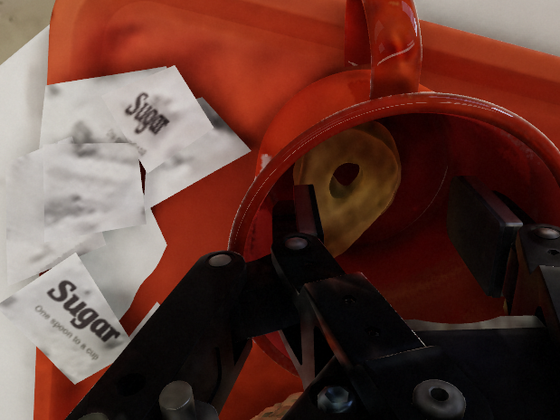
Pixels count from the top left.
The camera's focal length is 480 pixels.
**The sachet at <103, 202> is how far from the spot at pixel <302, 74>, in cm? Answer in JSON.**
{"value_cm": 9.0}

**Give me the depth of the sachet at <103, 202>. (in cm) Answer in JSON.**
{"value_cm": 18.1}

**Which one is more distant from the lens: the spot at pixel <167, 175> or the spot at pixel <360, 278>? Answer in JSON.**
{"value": "spot at pixel <167, 175>"}

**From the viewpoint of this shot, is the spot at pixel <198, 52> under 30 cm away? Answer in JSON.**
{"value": true}

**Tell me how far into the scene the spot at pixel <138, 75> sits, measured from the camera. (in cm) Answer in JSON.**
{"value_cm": 16.2}

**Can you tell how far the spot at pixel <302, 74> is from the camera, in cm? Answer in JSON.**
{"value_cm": 18.1}

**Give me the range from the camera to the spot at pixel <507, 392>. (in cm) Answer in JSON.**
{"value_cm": 7.4}

